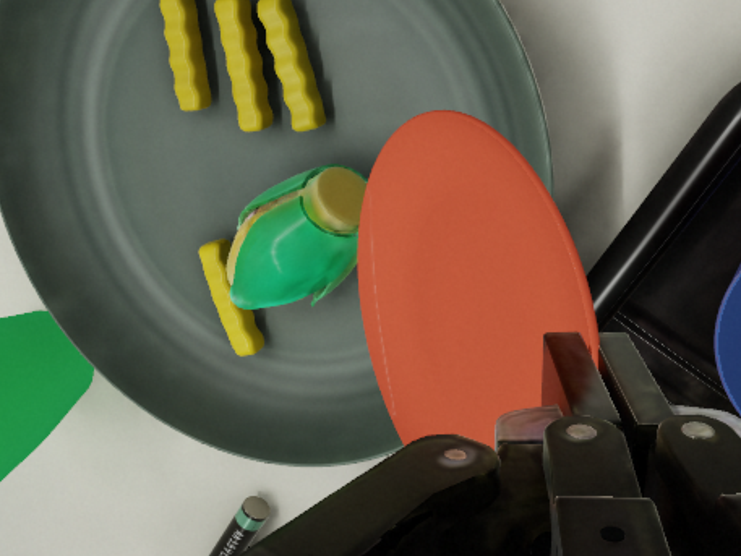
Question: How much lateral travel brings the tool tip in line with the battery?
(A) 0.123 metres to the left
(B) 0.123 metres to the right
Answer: (A) 0.123 metres to the left

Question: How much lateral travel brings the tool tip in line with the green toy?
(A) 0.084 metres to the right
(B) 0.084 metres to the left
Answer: (B) 0.084 metres to the left

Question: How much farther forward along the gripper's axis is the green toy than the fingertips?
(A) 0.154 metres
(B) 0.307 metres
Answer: (A) 0.154 metres

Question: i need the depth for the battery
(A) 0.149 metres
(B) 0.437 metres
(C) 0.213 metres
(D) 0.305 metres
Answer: (B) 0.437 metres

